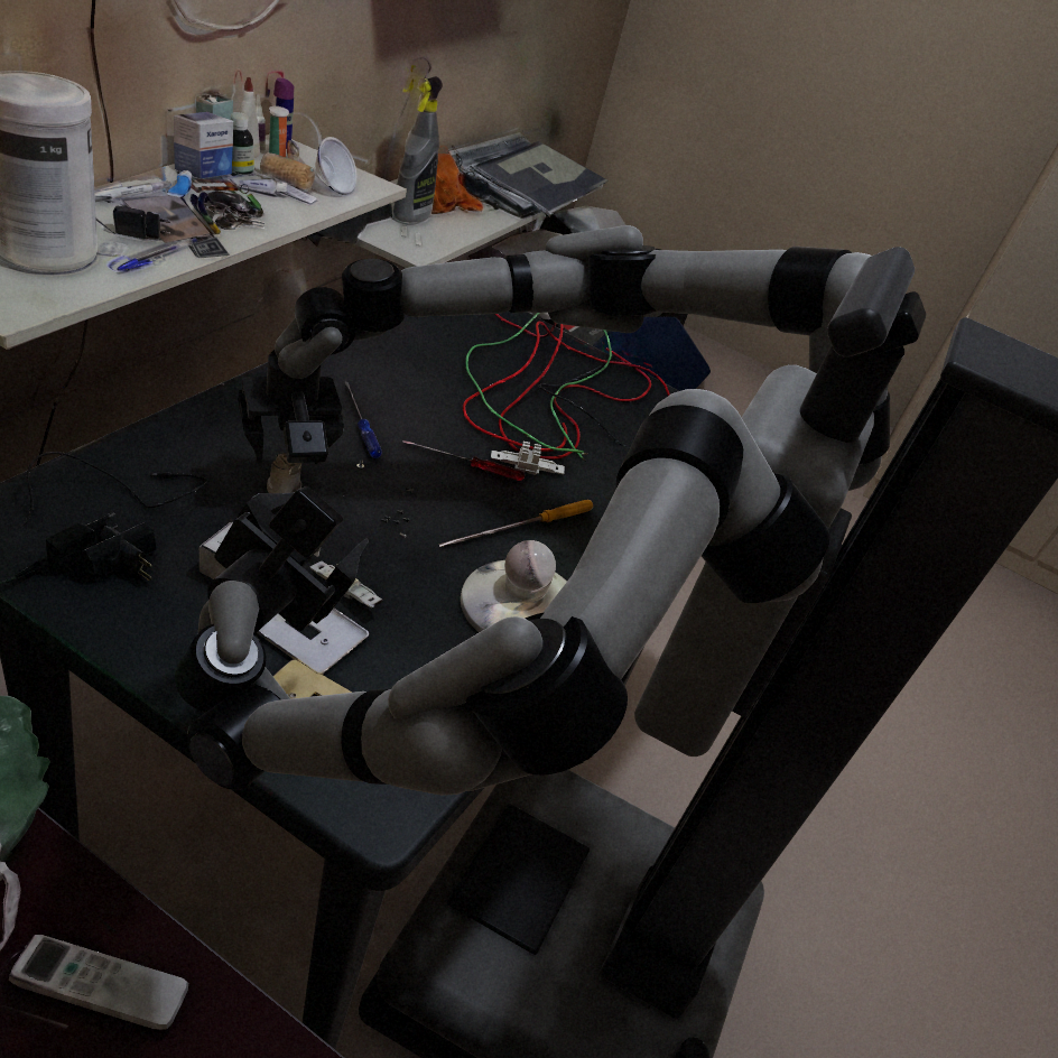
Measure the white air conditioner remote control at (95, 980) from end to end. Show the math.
Physical size ≈ 14.7 cm
Endpoints: (19, 957), (180, 1007)
Size in pixels = √((180 − 19)² + (1007 − 957)²) = 169 px
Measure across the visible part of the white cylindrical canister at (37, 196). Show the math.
Physical size ≈ 18.8 cm
Endpoints: (34, 125), (42, 271)
Size in pixels = √((42 − 34)² + (271 − 125)²) = 146 px
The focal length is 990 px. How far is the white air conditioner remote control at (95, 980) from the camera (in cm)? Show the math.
Distance = focal length × physical size ÷ size in pixels = 990 × 14.7 ÷ 169 = 86.1 cm
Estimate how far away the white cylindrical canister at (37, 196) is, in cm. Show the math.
Distance = focal length × physical size ÷ size in pixels = 990 × 18.8 ÷ 146 = 127.5 cm
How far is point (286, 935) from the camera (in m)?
1.54
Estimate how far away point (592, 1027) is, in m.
1.36
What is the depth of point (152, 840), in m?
1.59
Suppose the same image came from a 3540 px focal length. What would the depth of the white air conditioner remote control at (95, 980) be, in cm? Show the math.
Distance = focal length × physical size ÷ size in pixels = 3540 × 14.7 ÷ 169 = 307.9 cm
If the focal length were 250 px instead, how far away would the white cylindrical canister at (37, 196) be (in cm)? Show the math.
Distance = focal length × physical size ÷ size in pixels = 250 × 18.8 ÷ 146 = 32.2 cm
